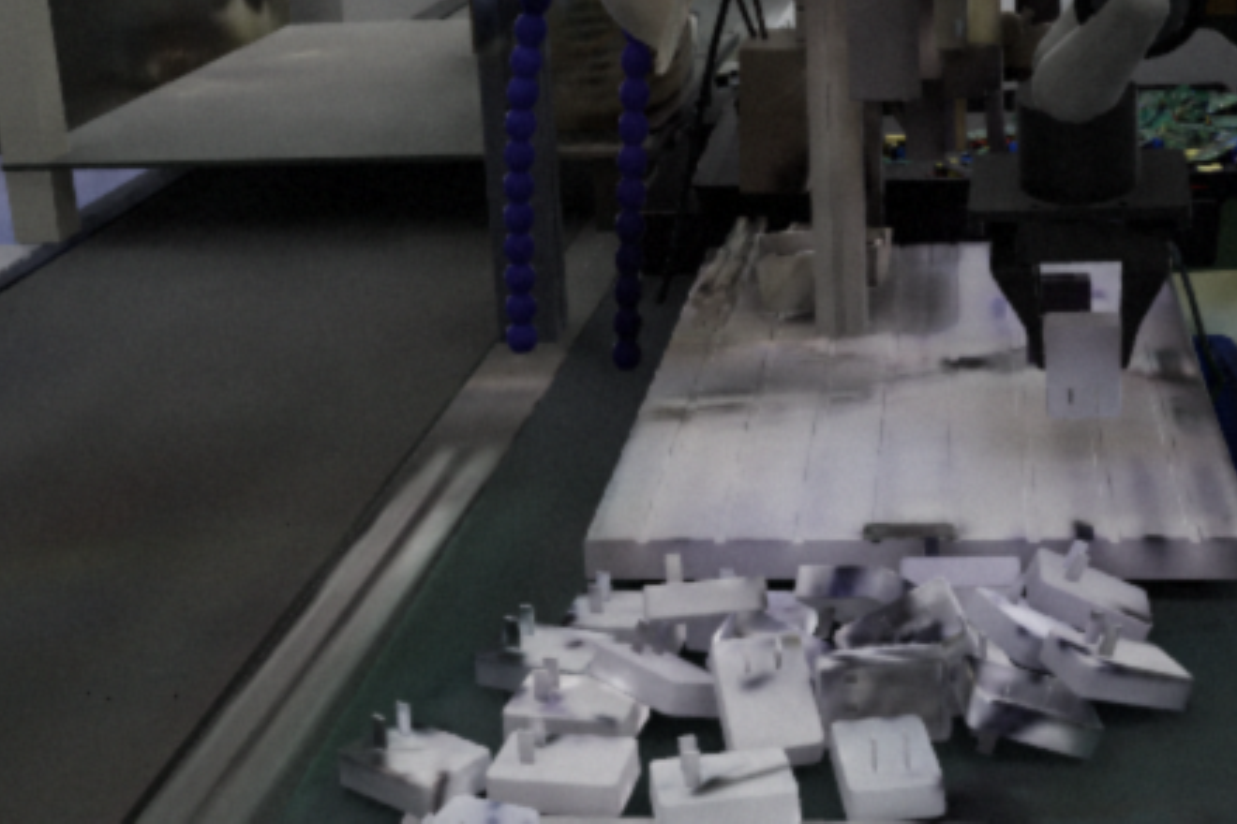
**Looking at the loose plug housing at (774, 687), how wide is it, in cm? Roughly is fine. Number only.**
4

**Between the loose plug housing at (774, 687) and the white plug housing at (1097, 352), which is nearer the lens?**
loose plug housing

